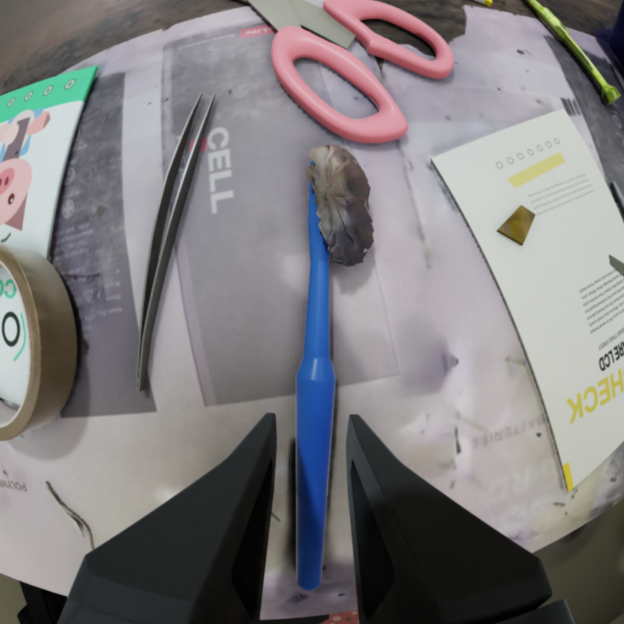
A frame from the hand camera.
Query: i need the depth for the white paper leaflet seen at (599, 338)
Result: about 0.133 m
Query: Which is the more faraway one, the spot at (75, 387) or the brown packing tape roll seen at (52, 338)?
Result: the spot at (75, 387)
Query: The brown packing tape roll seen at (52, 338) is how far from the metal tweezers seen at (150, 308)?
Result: about 0.045 m
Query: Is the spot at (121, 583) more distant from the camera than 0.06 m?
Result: no
